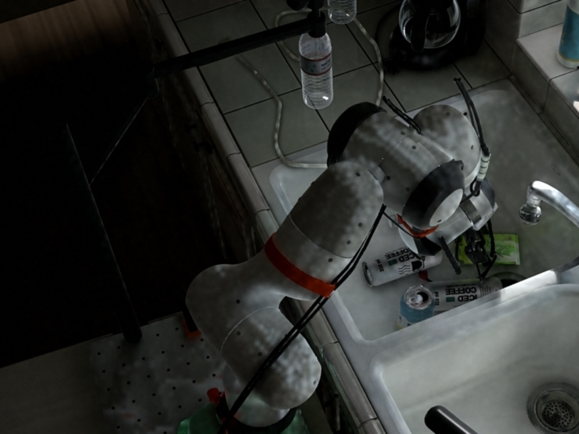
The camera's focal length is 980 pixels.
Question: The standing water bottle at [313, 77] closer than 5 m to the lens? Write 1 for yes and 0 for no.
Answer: 1

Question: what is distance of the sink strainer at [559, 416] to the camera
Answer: about 1.78 m

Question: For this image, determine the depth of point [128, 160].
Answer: about 3.15 m

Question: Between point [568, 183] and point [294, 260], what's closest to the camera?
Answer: point [294, 260]

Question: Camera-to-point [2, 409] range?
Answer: about 1.80 m

